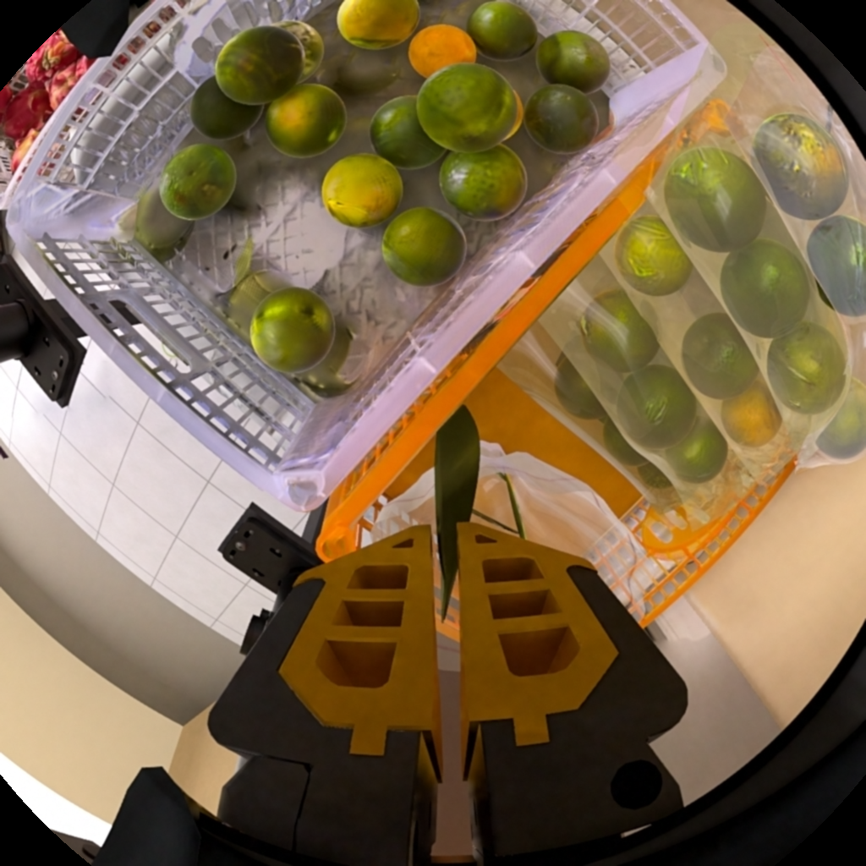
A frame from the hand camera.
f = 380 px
lateral correction for the green lime at column 294, row 344: Left by 9.0 cm
jaw tip to the lime at column 433, row 243 distance: 18.9 cm
the green lime at column 294, row 344 ahead of fingertips along the tool axis: 15.5 cm
